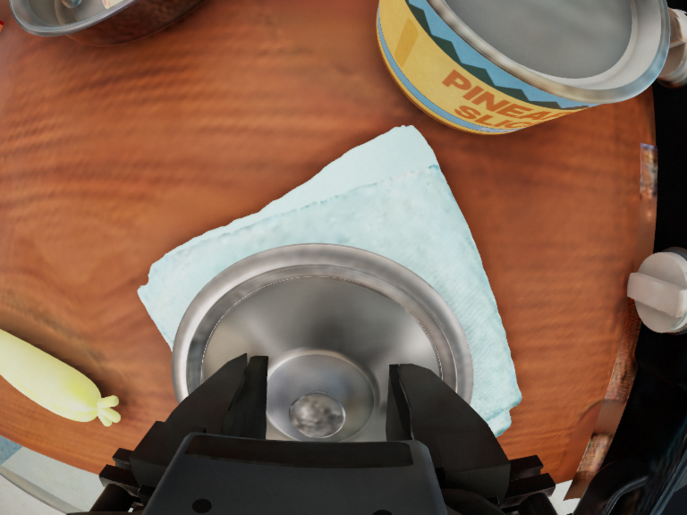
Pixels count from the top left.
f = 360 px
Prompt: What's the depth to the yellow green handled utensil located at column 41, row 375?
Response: 9.8 centimeters or so.

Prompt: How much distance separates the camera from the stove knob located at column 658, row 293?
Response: Its depth is about 9.1 centimeters.

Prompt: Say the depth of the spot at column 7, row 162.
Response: I'd say 10.0 centimeters.

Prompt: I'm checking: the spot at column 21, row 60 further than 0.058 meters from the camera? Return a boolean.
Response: True

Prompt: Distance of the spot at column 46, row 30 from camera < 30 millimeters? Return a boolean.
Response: False

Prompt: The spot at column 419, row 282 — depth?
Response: Close to 9.9 centimeters.

